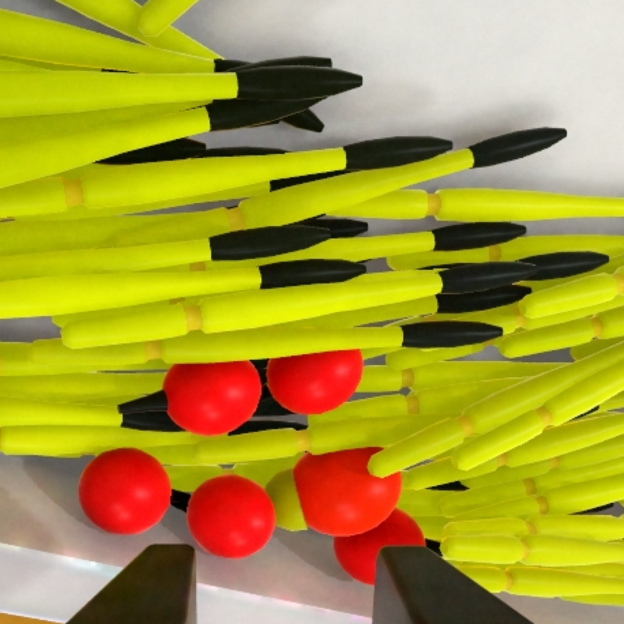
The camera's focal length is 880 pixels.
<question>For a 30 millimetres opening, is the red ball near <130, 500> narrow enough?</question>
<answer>yes</answer>
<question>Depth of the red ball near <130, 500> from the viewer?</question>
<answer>109 millimetres</answer>
